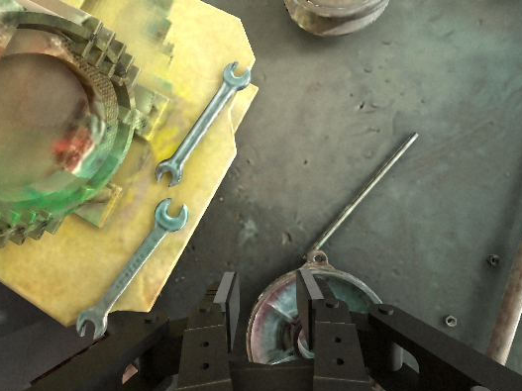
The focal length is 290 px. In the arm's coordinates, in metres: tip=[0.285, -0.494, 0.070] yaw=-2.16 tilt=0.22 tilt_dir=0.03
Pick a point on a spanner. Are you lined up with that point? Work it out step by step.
Spanner: at (175, 224)
Spot straight below the gripper: (281, 262)
Offset right in the picture ≈ -0.069 m
Offset up in the picture ≈ 0.036 m
Picture right, in the arm's axes = (cos(yaw), sin(yaw)) = (cos(-2.16), sin(-2.16)) = (-0.556, -0.831)
Picture up, in the arm's axes = (-sin(yaw), cos(yaw)) = (0.831, -0.556)
Move = offset right × picture right + offset up × picture up = -0.069 × (-0.556, -0.831) + 0.036 × (0.831, -0.556) = (0.068, 0.037) m
Goal = tip + move = (0.285, -0.494) + (0.068, 0.037) = (0.353, -0.457) m
Length of the move = √(0.068² + 0.037²) = 0.077 m
Lined up (within 0.02 m)? 0.077 ≥ 0.02, so no
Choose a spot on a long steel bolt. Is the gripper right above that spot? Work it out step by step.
Long steel bolt: at (390, 160)
Spot straight below the gripper: (281, 262)
Offset right in the picture ≈ 0.092 m
Offset up in the picture ≈ 0.081 m
Picture right, in the arm's axes = (cos(yaw), sin(yaw)) = (cos(-2.16), sin(-2.16)) = (-0.556, -0.831)
Picture up, in the arm's axes = (-sin(yaw), cos(yaw)) = (0.831, -0.556)
Move = offset right × picture right + offset up × picture up = 0.092 × (-0.556, -0.831) + 0.081 × (0.831, -0.556) = (0.016, -0.121) m
Goal = tip + move = (0.285, -0.494) + (0.016, -0.121) = (0.301, -0.615) m
Length of the move = √(0.016² + (-0.121)²) = 0.122 m
Lined up (within 0.02 m)? 0.122 ≥ 0.02, so no
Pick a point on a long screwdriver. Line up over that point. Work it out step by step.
Long screwdriver: at (518, 280)
Spot straight below the gripper: (281, 262)
Offset right in the picture ≈ 0.171 m
Offset up in the picture ≈ -0.012 m
Picture right, in the arm's axes = (cos(yaw), sin(yaw)) = (cos(-2.16), sin(-2.16)) = (-0.556, -0.831)
Picture up, in the arm's axes = (-sin(yaw), cos(yaw)) = (0.831, -0.556)
Move = offset right × picture right + offset up × picture up = 0.171 × (-0.556, -0.831) + (-0.012) × (0.831, -0.556) = (-0.105, -0.135) m
Goal = tip + move = (0.285, -0.494) + (-0.105, -0.135) = (0.180, -0.629) m
Length of the move = √((-0.105)² + (-0.135)²) = 0.171 m
Lined up to begin with (within 0.02 m)? 0.171 ≥ 0.02, so no
